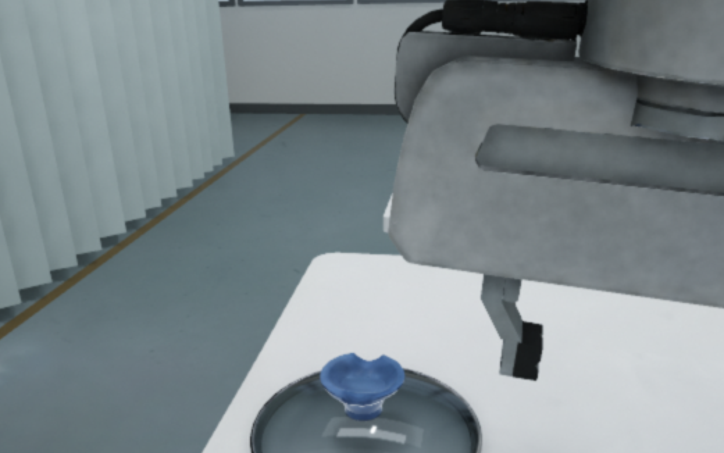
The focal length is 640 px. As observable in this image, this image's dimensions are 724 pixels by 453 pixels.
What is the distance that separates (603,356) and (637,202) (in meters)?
0.413

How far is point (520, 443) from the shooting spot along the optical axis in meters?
0.467

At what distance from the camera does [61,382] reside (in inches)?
73.09

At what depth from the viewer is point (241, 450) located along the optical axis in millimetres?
465

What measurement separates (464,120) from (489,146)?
1.3 cm

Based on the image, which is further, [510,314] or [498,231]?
[510,314]

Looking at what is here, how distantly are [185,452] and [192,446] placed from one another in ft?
0.078

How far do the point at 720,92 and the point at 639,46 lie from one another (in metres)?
0.025

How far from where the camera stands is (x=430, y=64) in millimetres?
219

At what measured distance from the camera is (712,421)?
48.8cm

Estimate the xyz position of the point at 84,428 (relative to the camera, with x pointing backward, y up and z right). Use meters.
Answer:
(-1.657, -0.532, -0.731)

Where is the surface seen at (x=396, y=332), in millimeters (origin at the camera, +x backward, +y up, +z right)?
(-621, -104, 34)

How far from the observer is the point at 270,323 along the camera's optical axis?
2.171 metres

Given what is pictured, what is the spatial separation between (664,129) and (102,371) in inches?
78.13

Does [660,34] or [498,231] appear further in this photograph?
[498,231]

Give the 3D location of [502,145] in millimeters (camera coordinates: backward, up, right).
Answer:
(-212, 27, 46)

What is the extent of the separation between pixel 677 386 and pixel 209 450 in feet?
1.252

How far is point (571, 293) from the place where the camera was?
69.3 cm

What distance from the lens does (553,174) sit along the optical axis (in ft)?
0.690

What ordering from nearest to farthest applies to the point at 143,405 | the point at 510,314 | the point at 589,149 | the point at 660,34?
the point at 660,34 → the point at 589,149 → the point at 510,314 → the point at 143,405

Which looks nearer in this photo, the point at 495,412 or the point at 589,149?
the point at 589,149

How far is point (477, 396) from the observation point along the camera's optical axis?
1.713ft

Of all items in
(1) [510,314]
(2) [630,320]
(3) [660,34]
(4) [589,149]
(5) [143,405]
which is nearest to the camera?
(3) [660,34]
